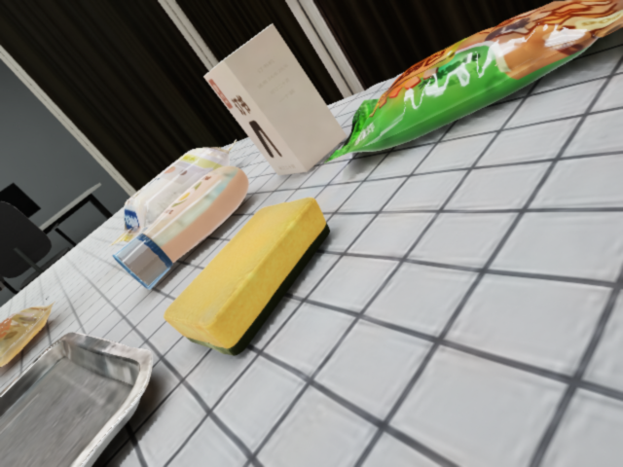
the mayonnaise bottle at (184,226) grasp width ... 5.1cm
distance the orange food packet at (12,329) to the mayonnaise bottle at (184,226) ... 31.7cm
real length of the mayonnaise bottle at (184,226) ... 11.8cm
required jaw opening for the white carton box ... 8.8cm
true length of the white carton box ... 12.8cm
the yellow sponge measured length ... 11.5cm
the mayonnaise bottle at (184,226) z distance from camera ... 40.9cm
proximity winner the orange food packet vs the yellow sponge ... The yellow sponge
